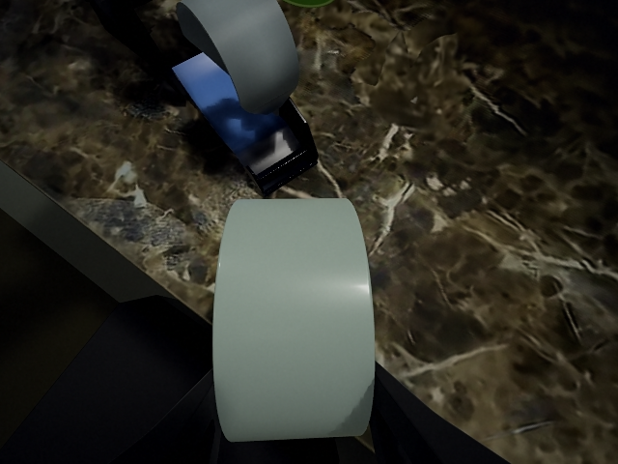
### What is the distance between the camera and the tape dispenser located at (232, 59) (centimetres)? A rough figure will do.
16 cm

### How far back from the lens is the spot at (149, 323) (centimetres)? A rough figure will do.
69 cm

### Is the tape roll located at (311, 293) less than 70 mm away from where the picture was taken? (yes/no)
no

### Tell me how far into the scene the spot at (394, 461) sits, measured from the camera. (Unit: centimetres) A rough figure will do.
8 cm

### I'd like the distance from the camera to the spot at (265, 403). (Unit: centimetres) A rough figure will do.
9 cm

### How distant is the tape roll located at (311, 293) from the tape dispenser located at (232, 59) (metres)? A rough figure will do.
0.13 m

